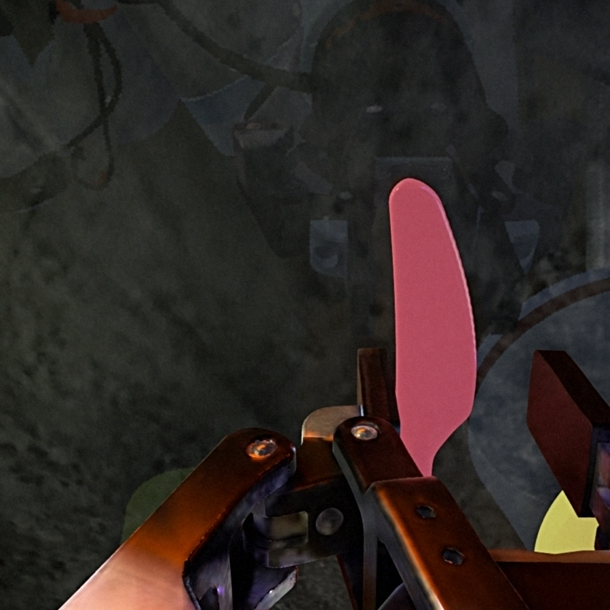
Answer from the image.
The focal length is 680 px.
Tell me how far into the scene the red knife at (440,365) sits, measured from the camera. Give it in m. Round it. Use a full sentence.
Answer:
Seen from the camera, the red knife at (440,365) lies at a depth of 0.18m.
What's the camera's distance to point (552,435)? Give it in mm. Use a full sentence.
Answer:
Looking through the camera, point (552,435) is about 152mm away.
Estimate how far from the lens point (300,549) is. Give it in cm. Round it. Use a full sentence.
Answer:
Point (300,549) is at a depth of 12cm.
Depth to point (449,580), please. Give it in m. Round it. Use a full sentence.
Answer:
Point (449,580) appears at a camera distance of 0.08m.
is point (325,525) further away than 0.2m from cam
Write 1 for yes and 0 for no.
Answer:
0
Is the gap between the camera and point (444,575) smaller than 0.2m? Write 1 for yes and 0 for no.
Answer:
1
